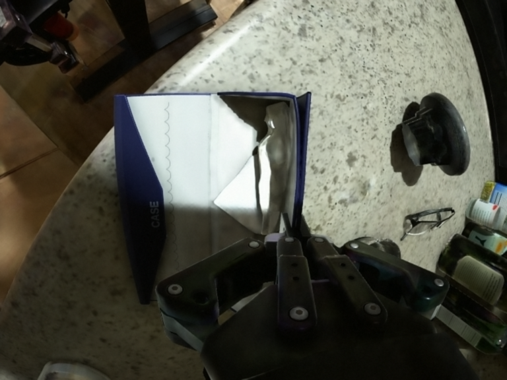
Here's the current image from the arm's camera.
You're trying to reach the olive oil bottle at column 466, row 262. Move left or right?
right
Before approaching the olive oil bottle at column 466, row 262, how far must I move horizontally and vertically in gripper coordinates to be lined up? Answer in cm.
right: 35.2, then down: 14.7
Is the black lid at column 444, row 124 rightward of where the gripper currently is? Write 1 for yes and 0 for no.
1
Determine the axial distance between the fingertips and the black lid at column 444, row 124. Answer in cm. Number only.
4.6
